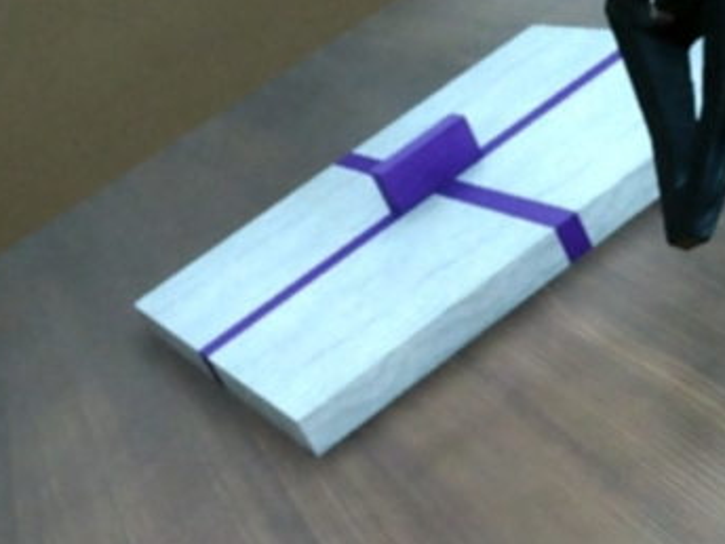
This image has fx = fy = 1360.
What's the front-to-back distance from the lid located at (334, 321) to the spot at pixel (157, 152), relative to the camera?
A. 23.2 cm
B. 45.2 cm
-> B.
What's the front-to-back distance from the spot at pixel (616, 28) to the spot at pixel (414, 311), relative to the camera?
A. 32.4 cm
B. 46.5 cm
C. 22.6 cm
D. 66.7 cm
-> C.
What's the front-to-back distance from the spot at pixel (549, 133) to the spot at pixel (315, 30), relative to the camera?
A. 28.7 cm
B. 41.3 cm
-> B.
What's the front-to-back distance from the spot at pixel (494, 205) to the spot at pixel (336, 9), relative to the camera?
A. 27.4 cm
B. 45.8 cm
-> B.
